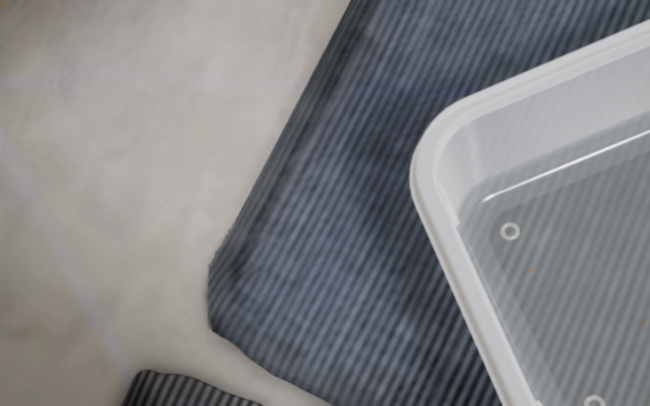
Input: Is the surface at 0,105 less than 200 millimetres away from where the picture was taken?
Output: no
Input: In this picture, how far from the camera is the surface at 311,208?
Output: 279 millimetres
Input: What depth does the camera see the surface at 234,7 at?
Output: 318 millimetres
